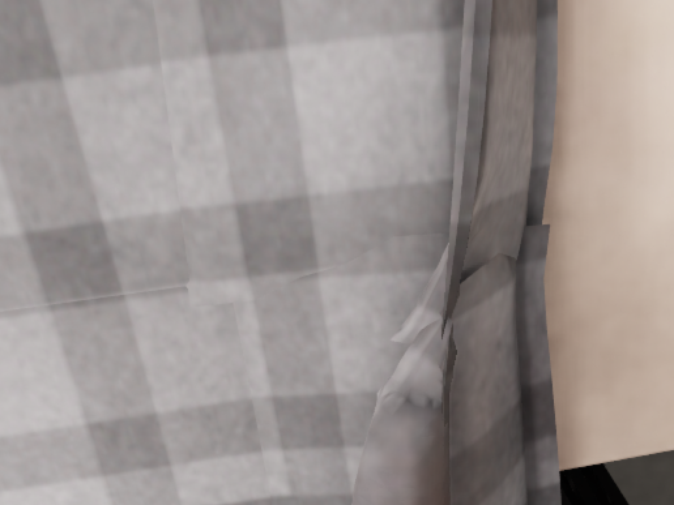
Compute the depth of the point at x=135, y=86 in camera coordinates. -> 133 mm
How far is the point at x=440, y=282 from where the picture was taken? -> 113 mm
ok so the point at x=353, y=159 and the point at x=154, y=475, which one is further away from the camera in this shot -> The point at x=154, y=475
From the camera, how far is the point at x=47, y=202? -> 139 mm
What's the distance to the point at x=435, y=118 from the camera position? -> 134 mm
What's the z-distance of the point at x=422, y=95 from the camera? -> 133 mm
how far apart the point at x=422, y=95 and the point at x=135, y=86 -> 49 mm
